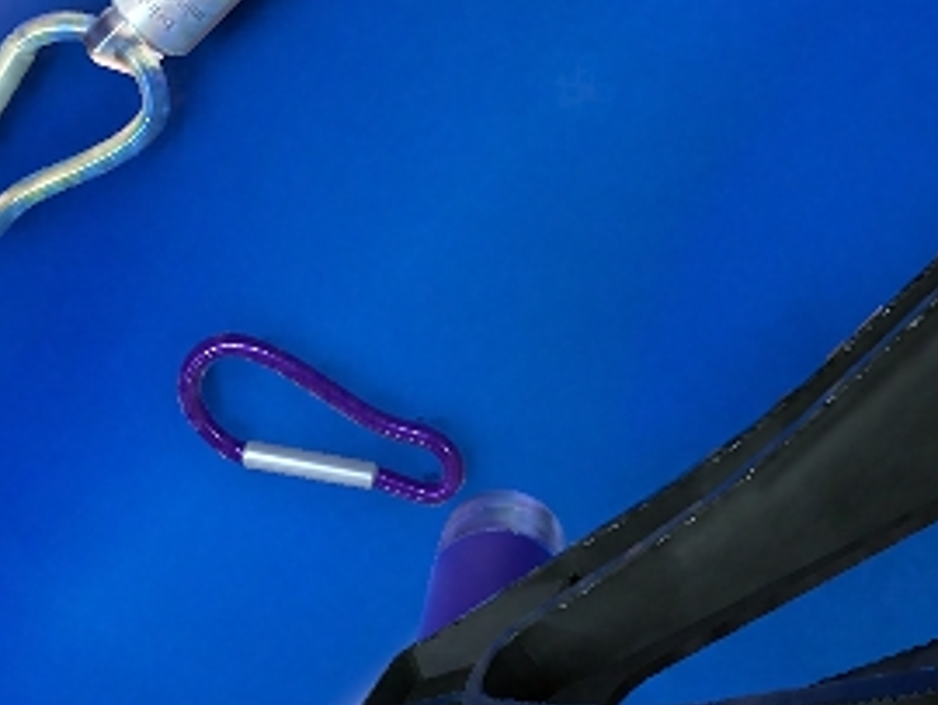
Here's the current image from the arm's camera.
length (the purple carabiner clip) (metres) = 0.046
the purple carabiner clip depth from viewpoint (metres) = 0.225
